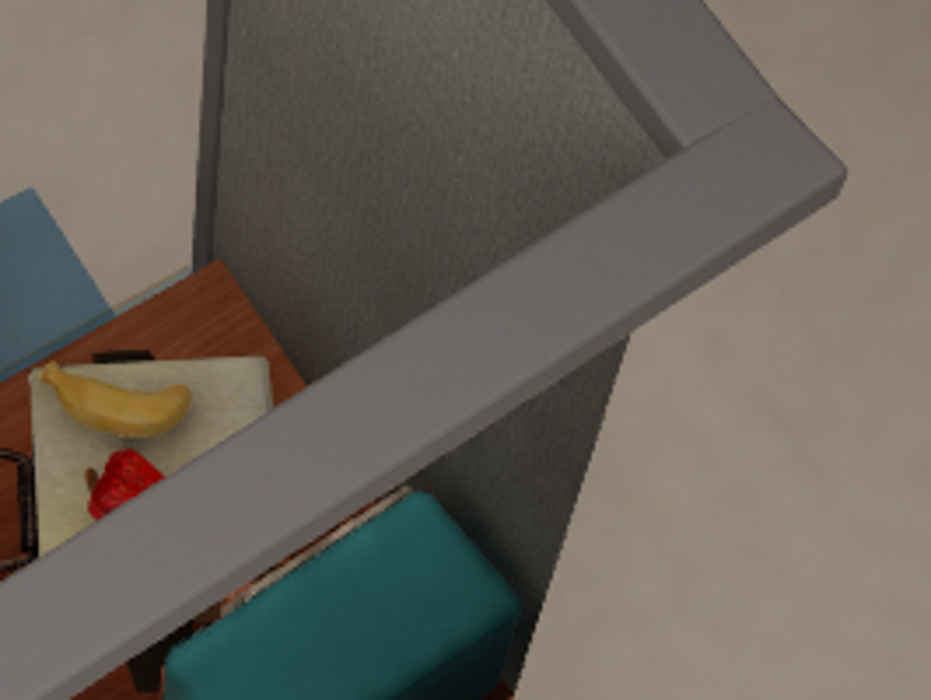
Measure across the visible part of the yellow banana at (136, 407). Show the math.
Physical span ≈ 8.2 cm
Endpoints: (56, 393), (182, 416)
Span in pixels = √((182 - 56)² + (416 - 393)²) = 128 px
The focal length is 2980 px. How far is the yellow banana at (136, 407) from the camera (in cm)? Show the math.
Distance = focal length × physical span / span in pixels = 2980 × 8.2 / 128 = 190.9 cm
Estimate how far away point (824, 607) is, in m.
2.82
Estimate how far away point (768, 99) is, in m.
1.40
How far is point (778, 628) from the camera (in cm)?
280.9
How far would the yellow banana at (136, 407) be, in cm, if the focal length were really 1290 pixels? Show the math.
Distance = focal length × physical span / span in pixels = 1290 × 8.2 / 128 = 82.6 cm
